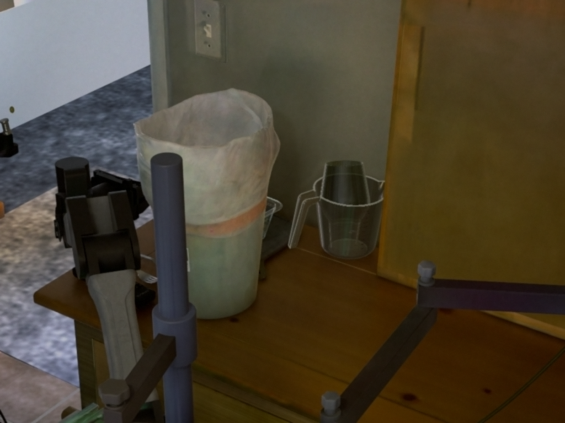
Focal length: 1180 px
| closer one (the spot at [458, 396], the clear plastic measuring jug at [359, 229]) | the spot at [458, 396] |
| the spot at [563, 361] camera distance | 1.9 m |
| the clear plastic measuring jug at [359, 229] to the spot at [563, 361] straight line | 0.4 m |
